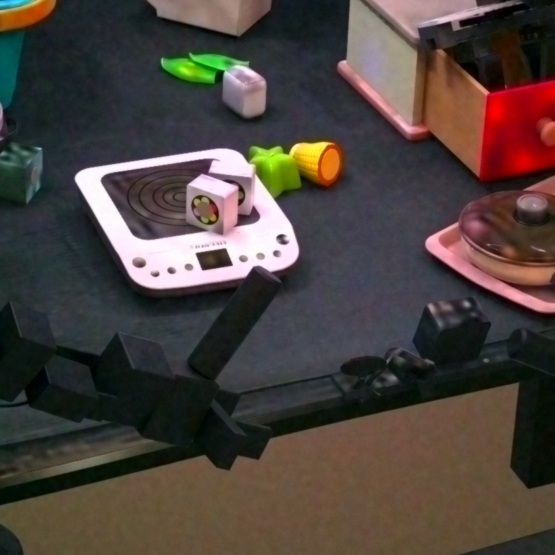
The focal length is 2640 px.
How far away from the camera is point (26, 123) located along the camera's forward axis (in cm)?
241.8

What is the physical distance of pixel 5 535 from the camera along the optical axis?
69.25 inches

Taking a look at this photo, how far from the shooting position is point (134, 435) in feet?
6.623

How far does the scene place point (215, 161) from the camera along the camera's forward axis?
2228mm

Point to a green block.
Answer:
(13, 165)

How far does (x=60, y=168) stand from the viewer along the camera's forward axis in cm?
235.2

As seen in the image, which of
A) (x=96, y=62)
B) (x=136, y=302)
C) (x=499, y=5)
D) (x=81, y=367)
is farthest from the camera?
(x=96, y=62)

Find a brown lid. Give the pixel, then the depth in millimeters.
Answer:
(500, 235), 2200 millimeters

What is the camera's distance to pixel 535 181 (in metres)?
2.367

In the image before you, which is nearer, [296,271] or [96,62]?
[296,271]

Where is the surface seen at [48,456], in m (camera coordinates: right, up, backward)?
(-0.172, -0.135, -1.992)

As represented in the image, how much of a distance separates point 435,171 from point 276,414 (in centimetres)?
40.5

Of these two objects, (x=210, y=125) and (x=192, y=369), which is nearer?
(x=192, y=369)

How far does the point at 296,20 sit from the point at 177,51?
0.138m

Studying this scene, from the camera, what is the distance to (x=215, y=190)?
218.8 cm

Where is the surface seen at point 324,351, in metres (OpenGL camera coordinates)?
(0.038, -0.059, -2.124)

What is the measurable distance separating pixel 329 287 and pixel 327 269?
2.8 cm

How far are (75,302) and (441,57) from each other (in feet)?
1.399

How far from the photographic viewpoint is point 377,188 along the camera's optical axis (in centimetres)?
234.5
